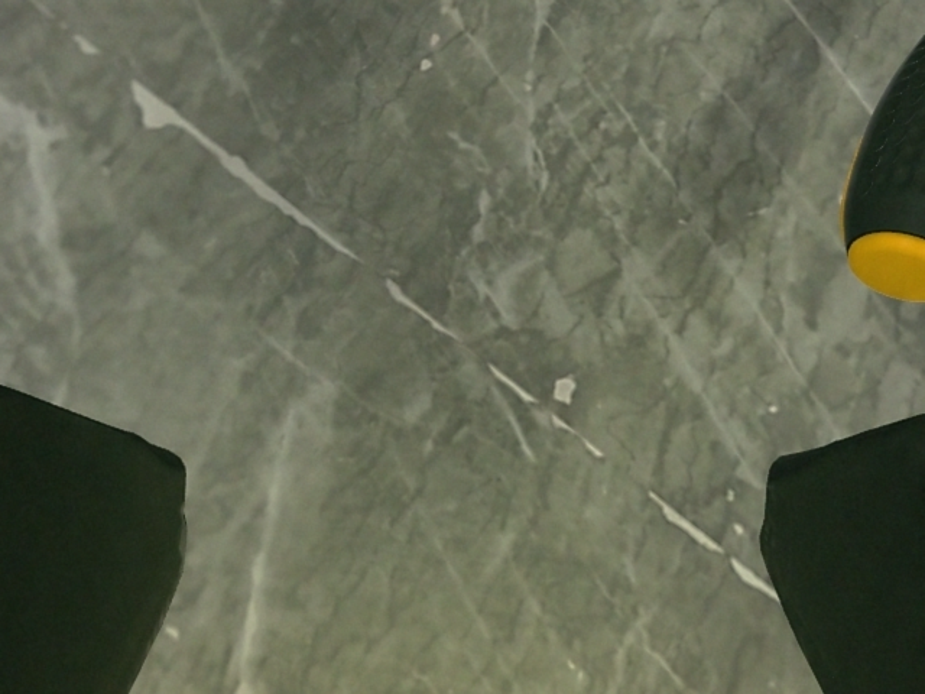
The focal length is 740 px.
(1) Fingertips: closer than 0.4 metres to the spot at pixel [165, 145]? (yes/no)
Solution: Yes
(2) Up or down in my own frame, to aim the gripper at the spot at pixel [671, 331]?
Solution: Down
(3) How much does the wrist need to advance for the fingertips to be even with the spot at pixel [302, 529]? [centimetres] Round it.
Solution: 10 centimetres
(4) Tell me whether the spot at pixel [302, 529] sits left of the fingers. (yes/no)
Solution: Yes
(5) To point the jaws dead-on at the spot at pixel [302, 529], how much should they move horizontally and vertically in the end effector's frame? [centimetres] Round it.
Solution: Left 5 centimetres and down 9 centimetres
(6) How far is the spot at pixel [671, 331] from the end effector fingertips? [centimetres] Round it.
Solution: 16 centimetres
